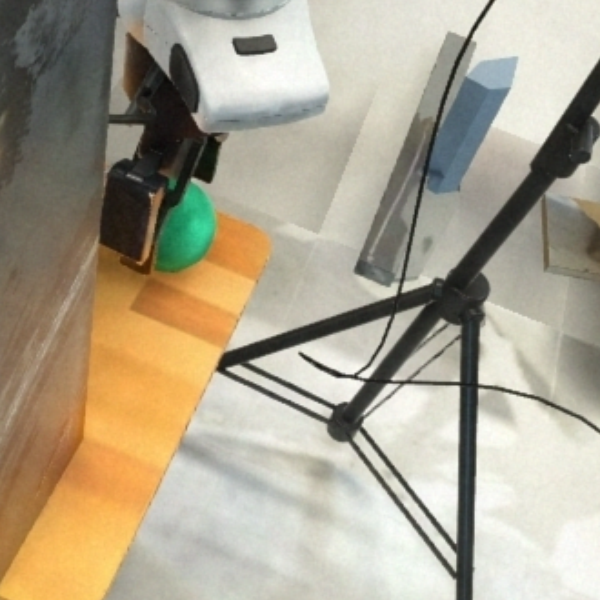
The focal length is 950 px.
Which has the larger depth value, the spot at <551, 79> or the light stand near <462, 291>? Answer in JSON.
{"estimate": "spot at <551, 79>"}
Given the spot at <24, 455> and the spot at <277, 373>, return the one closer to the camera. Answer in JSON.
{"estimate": "spot at <24, 455>"}
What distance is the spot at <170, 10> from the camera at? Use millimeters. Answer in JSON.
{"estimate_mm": 427}
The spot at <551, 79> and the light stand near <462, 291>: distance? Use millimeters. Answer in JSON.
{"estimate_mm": 1071}
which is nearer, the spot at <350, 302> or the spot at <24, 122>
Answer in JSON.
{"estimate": "spot at <24, 122>"}
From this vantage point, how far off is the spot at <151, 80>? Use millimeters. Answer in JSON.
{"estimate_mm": 464}
